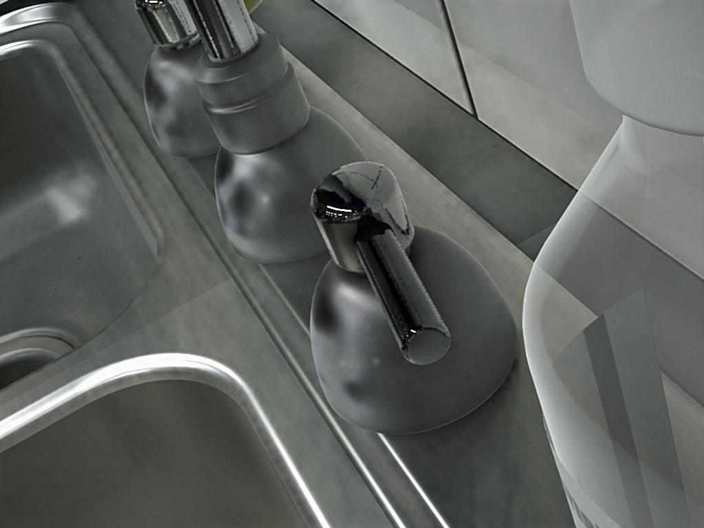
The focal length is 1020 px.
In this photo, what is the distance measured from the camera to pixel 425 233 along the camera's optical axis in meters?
0.29

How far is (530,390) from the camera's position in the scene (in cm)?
28.1

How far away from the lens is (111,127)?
20.39 inches

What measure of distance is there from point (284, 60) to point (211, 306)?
0.09 m

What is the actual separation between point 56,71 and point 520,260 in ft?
1.39

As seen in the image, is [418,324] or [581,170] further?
[581,170]

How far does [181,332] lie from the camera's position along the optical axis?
0.37 metres

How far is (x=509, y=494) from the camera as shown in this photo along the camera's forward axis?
258 mm

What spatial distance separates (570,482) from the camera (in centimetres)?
13.7

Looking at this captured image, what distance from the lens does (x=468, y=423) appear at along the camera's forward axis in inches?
11.01

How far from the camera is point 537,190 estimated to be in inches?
14.06

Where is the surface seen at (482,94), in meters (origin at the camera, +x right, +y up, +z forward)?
(0.049, 0.063, 0.380)

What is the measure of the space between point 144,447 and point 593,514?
0.28m

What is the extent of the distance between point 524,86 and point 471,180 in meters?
0.05

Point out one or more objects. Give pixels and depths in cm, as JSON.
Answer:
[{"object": "faucet handle", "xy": [372, 194], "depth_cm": 26.0}, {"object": "faucet spout", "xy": [222, 18], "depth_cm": 32.8}]

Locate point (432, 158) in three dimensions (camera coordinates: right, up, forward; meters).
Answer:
(0.031, 0.041, 0.394)

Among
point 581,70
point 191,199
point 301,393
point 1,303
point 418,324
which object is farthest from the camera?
point 1,303

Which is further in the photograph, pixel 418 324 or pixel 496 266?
pixel 496 266
